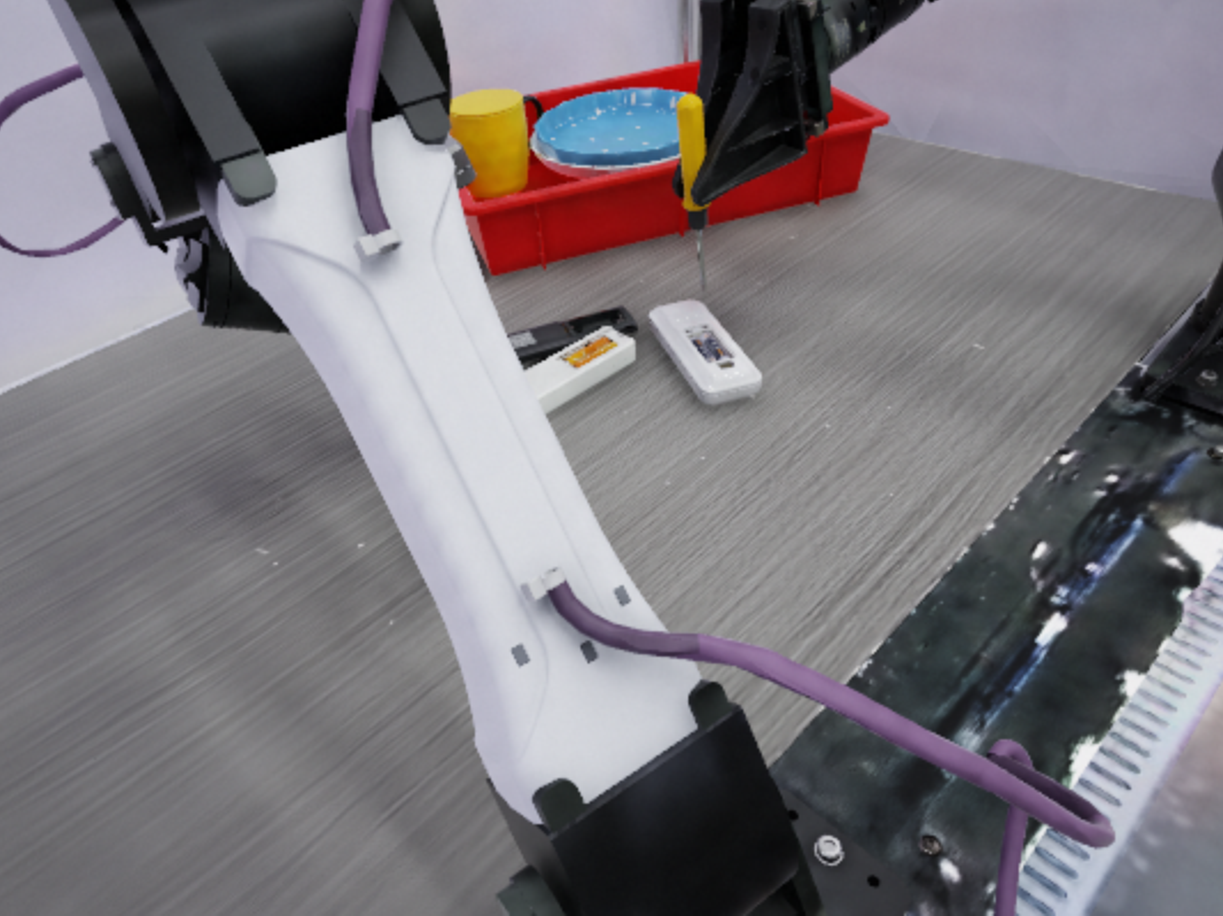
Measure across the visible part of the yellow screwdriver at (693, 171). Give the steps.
Actual span ≈ 14.1 cm
Opposite edges: (687, 94), (703, 291)
Span in the image = √((703 - 687)² + (291 - 94)²) = 198 px
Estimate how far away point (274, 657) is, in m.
0.490
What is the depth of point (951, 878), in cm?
35.9
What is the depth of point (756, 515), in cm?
53.8
